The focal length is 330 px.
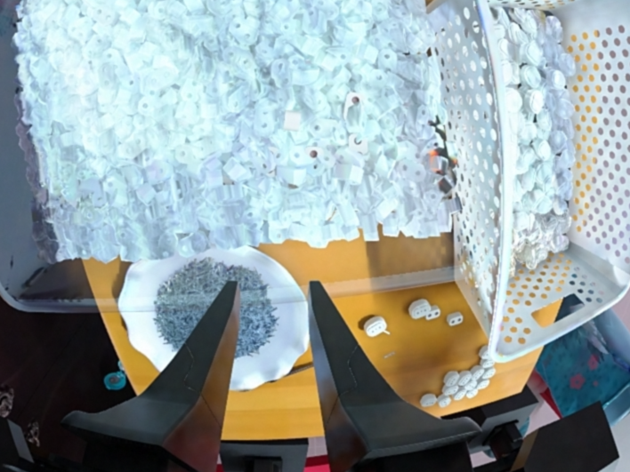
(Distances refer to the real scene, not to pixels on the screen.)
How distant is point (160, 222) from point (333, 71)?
130 mm

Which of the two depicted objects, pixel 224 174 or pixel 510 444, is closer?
pixel 224 174

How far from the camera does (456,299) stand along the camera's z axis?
34.0 cm

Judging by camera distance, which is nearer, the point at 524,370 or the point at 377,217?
the point at 377,217

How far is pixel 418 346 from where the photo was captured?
361mm

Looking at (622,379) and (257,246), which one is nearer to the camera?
(257,246)

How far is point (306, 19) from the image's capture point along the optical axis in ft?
0.495

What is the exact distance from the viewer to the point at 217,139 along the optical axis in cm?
16.7

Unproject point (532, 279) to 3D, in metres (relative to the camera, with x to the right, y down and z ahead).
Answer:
(0.240, 0.048, 0.302)

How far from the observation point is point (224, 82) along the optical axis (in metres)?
0.162

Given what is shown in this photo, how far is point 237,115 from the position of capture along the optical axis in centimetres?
17.6

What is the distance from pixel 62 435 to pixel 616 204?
103.9cm

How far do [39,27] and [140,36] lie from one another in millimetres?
85

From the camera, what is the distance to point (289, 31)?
0.156 meters

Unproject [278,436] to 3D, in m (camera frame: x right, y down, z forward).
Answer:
(-0.046, 0.289, 0.407)

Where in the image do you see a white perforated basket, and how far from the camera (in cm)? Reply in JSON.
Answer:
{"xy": [605, 272], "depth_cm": 26.4}

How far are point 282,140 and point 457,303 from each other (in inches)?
11.05

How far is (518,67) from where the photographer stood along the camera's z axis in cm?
23.4
